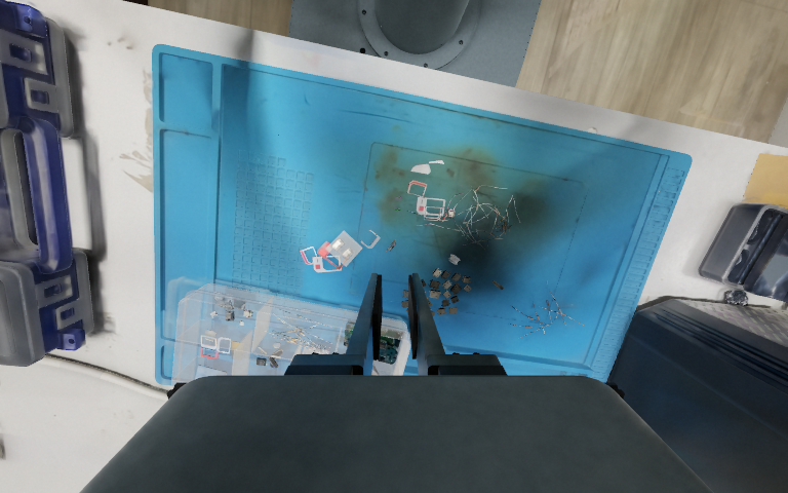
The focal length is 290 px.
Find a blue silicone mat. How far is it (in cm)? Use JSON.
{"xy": [245, 182], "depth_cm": 24.8}
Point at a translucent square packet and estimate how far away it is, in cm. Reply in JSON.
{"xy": [346, 243], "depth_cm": 25.6}
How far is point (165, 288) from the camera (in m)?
0.27
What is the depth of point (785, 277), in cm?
25.9
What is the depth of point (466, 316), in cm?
28.7
